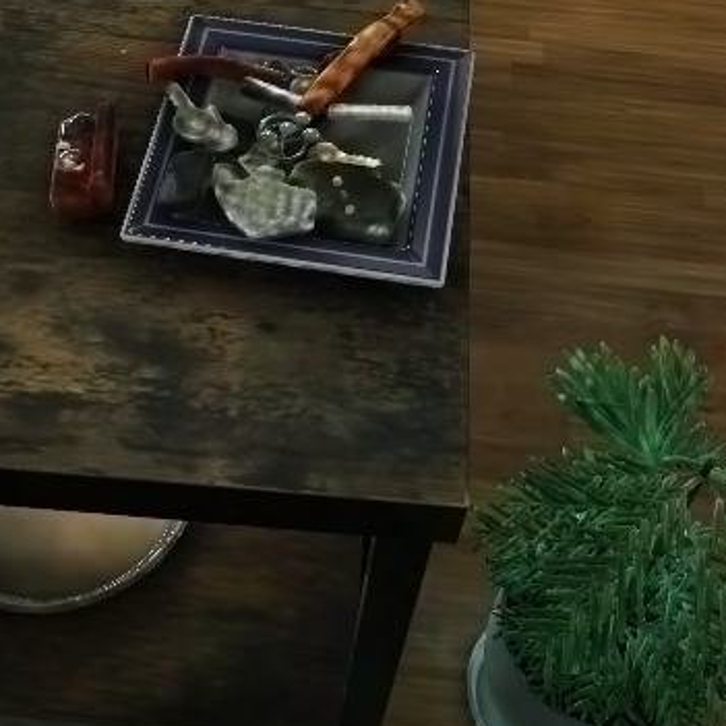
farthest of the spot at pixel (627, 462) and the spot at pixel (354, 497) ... The spot at pixel (627, 462)
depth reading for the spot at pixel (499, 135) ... 166.1 cm
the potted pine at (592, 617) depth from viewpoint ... 74.1 cm
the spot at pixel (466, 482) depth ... 42.3 cm
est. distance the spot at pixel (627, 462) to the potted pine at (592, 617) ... 10.8 cm
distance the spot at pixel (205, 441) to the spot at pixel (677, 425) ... 52.5 cm
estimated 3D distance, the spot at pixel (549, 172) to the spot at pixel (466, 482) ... 126.4 cm
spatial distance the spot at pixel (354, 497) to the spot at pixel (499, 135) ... 132.3 cm
